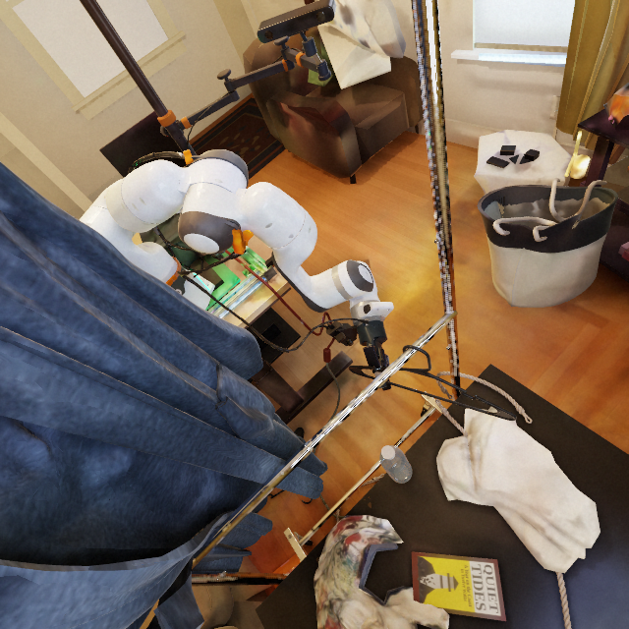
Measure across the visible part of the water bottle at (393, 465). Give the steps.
True size ≈ 5.9 cm
Opposite edges: (386, 471), (405, 456)
Size in the image = √((405 − 386)² + (471 − 456)²) = 24 px
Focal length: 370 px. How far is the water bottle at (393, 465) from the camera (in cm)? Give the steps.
Depth = focal length × true size ÷ size in the image = 370 × 5.9 ÷ 24 = 91.0 cm
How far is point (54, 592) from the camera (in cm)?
30.8
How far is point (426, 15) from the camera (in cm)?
34.9
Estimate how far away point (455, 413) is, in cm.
103.5
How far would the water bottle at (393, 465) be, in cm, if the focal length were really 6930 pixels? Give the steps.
Depth = focal length × true size ÷ size in the image = 6930 × 5.9 ÷ 24 = 1703.6 cm
